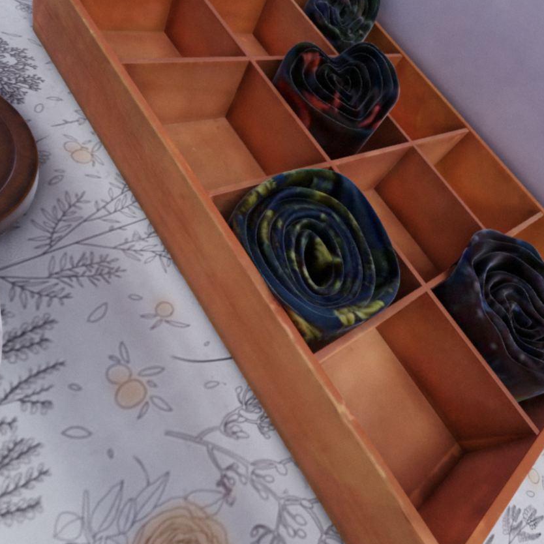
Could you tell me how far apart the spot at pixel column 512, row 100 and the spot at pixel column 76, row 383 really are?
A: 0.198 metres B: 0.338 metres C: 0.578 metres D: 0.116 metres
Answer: B
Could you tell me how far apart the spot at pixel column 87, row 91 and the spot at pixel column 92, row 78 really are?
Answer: 0.011 metres.
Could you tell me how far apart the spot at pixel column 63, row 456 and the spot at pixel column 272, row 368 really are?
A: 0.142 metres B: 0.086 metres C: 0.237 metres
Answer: B
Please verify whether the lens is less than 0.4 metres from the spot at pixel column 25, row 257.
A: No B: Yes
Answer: B
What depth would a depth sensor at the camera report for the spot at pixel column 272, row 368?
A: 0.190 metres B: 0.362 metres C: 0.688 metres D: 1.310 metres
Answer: A
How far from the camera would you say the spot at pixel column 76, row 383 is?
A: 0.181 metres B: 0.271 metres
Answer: A
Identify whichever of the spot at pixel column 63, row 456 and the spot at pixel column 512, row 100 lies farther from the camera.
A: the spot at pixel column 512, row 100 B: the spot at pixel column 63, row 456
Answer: A
